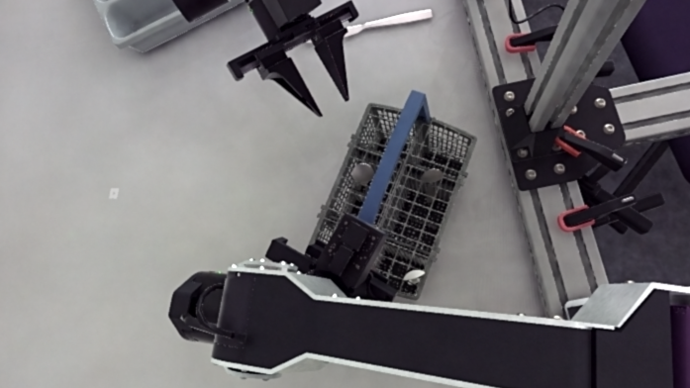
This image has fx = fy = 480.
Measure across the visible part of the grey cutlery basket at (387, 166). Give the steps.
Actual size ≈ 14.8 cm
Opposite edges: (342, 165), (450, 211)
Apparent size = √((450 − 342)² + (211 − 165)²) = 117 px
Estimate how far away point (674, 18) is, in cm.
101.1
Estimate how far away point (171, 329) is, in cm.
69.7
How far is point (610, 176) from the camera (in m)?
1.42
